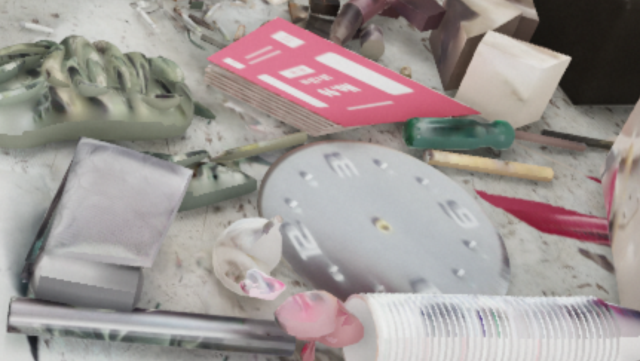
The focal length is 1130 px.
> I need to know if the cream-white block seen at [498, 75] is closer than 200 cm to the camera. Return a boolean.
true
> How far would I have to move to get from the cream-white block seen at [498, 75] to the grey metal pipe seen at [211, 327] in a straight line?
39.6 cm
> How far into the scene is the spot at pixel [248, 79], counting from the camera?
93.2 cm
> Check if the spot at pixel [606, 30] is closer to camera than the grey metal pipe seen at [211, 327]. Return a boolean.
false
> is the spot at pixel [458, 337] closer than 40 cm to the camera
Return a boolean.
false
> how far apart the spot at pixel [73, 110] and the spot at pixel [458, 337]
32.9 cm
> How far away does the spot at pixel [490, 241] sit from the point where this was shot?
90.2 cm
